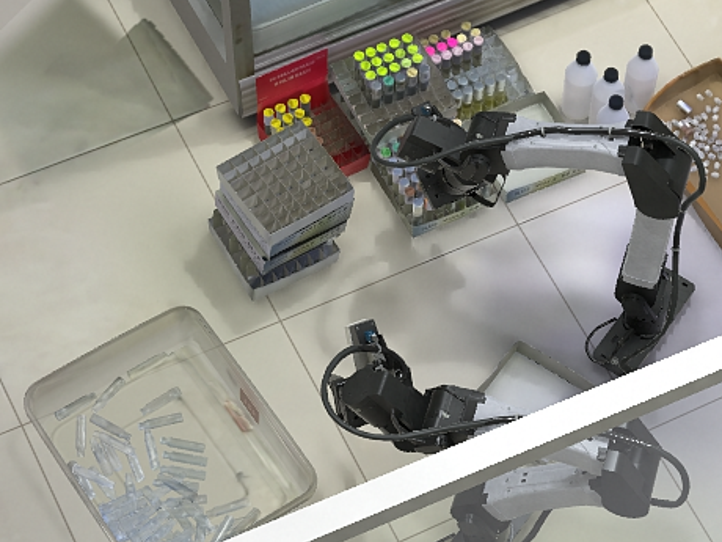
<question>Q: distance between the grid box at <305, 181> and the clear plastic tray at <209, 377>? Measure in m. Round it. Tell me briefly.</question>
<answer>Close to 0.3 m.</answer>
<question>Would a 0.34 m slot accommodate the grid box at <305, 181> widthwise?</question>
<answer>yes</answer>
